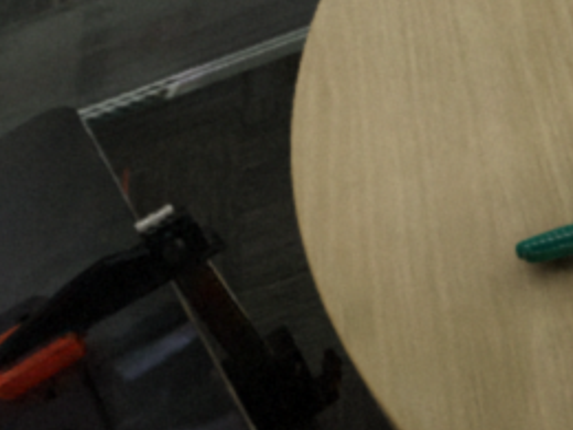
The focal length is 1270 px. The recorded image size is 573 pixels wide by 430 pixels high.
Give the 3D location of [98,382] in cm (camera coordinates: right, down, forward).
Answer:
(-7.2, 6.5, 49.6)

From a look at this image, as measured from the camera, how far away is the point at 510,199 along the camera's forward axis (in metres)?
0.542

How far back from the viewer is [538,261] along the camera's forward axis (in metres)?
0.497

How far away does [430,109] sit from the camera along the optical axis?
61.2 centimetres

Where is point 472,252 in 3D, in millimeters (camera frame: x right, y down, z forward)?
(78, 15, 527)

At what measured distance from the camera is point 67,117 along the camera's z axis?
2.134 ft

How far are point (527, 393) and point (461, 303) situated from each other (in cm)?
6.0

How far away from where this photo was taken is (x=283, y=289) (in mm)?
1732

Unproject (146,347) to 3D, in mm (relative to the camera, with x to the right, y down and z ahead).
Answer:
(-54, 52, 500)

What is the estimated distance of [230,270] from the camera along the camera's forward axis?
5.931 ft

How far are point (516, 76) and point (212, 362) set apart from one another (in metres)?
0.222

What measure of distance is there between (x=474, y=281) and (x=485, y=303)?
1.5 centimetres

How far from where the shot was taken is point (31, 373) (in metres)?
0.484

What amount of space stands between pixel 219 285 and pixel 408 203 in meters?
0.108

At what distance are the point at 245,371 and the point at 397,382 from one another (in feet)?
0.235

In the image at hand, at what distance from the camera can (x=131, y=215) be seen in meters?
0.568

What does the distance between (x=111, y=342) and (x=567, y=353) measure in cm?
18.0

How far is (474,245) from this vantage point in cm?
53.0
